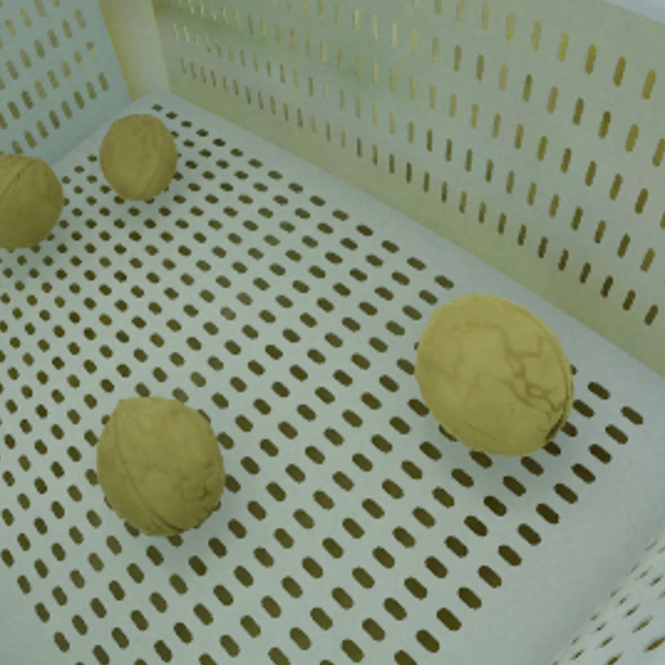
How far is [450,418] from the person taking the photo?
0.607ft

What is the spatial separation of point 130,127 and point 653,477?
0.216 metres

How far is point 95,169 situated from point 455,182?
0.536 ft

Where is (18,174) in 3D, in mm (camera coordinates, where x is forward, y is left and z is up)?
(263, 115, 61)

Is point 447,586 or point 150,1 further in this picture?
point 150,1

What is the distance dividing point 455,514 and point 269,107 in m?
0.172

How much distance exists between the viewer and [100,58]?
1.050 feet

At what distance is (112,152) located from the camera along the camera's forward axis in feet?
0.894

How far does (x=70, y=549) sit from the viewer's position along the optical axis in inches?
8.34

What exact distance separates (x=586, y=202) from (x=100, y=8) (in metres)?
0.233

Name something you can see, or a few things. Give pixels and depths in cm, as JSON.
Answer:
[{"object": "walnut", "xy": [162, 477], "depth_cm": 18.4}]

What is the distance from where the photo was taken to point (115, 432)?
18.9 cm

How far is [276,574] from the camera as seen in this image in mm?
195

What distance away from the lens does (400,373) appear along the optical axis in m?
0.223

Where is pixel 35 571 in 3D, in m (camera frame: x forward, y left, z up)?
(0.210, 0.090, -0.072)

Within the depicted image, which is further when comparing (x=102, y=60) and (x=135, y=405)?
(x=102, y=60)

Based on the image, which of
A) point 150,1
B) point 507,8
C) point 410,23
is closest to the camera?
point 507,8

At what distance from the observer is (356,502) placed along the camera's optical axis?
0.664 feet
